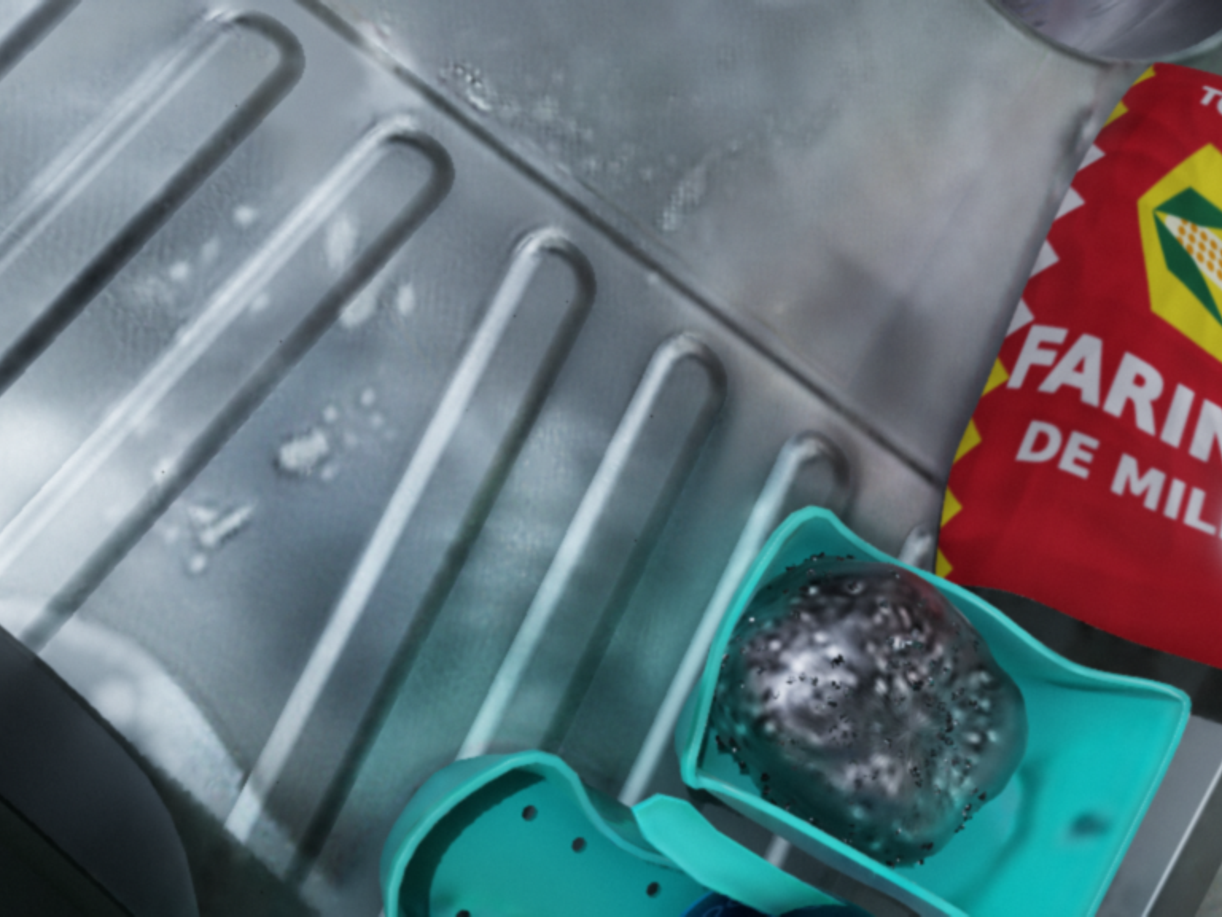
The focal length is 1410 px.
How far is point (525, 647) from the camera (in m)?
0.377
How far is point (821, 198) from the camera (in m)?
0.409
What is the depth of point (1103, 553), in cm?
37.8
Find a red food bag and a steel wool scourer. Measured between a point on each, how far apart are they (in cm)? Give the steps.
Red food bag: pixel (1197, 344), depth ≈ 38.4 cm
Steel wool scourer: pixel (834, 640), depth ≈ 35.3 cm
Gap across the image ≈ 12.9 cm
Depth gap = 38.4 − 35.3 = 3.1 cm
Straight-line distance = √(gap across the image² + depth gap²) = √(12.9² + 3.1²) = 13.3 cm
